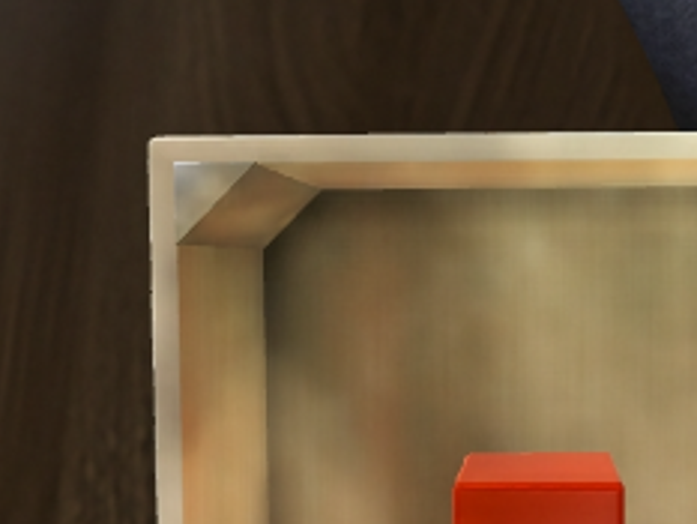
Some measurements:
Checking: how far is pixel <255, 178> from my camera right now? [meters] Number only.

0.185

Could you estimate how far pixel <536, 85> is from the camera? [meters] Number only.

0.229

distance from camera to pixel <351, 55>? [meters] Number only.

0.237

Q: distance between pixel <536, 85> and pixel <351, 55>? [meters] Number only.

0.045

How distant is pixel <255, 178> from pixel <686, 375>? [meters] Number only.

0.109

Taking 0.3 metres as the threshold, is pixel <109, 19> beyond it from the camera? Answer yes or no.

No.

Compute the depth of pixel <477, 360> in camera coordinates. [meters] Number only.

0.227

